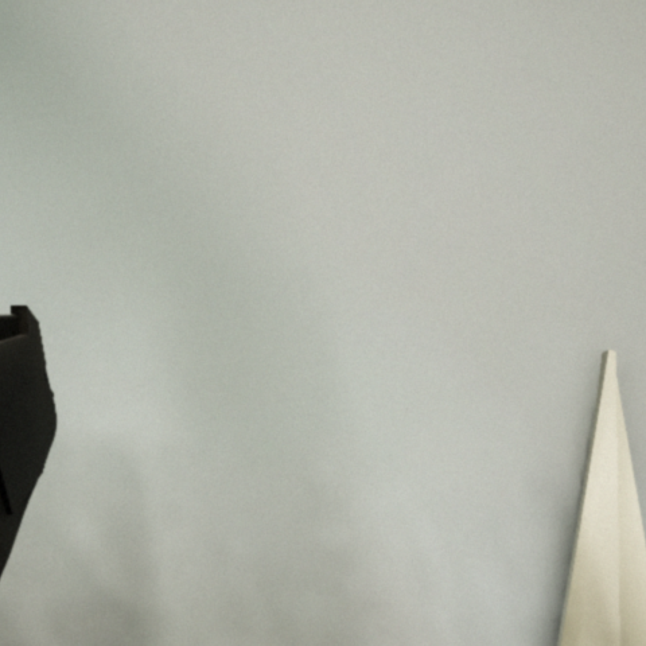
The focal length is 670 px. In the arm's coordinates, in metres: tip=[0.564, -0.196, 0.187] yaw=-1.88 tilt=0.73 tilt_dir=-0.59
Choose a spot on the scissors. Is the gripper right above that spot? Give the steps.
Scissors: at (610, 504)
Spot straight below the gripper: (331, 443)
Error right in the image ≈ 0.068 m
Error up in the image ≈ -0.014 m
Image right, in the arm's axes = (cos(yaw), sin(yaw)) = (cos(-1.88), sin(-1.88)) = (-0.304, -0.953)
Image up, in the arm's axes = (-sin(yaw), cos(yaw)) = (0.953, -0.304)
Move = error right × image right + error up × image up = 0.068 × (-0.304, -0.953) + (-0.014) × (0.953, -0.304) = (-0.034, -0.061) m
New position = tip + move = (0.564, -0.196) + (-0.034, -0.061) = (0.530, -0.257) m
Length of the move = √((-0.034)² + (-0.061)²) = 0.070 m
Lined up (within 0.02 m)? 0.070 ≥ 0.02, so no
